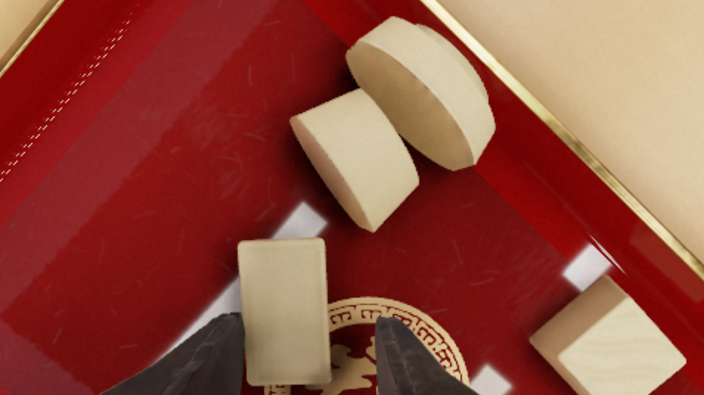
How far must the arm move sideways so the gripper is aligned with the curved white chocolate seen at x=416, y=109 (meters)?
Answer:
Right by 0.024m.
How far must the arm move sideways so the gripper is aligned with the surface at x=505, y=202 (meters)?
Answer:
Right by 0.050m.
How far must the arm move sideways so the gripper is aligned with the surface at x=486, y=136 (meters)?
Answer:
Right by 0.040m.
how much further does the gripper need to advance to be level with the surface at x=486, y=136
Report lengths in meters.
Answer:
Approximately 0.030m.
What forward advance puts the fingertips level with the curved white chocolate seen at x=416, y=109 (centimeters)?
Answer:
Approximately 3.7cm.
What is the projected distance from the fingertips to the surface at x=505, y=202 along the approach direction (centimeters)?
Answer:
Approximately 3.3cm.
